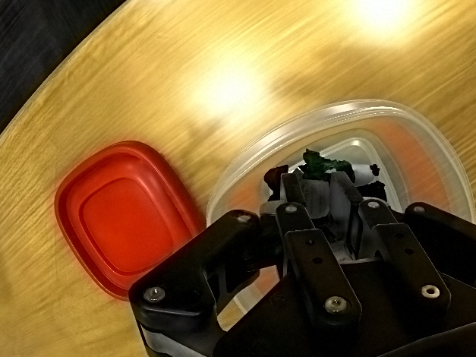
Camera view: pixel (x=106, y=28) left or right of the gripper?
=> Left
Tell me the along-axis distance from the gripper's tips to pixel (x=83, y=218).
=> 47 mm
need to line up on pixel (x=83, y=218), how much each way
=> Left by 160 mm; down by 46 mm
Would the hand remain short of pixel (x=106, y=28) following a 40 mm forward move along its axis? (Y/N)
=> Y
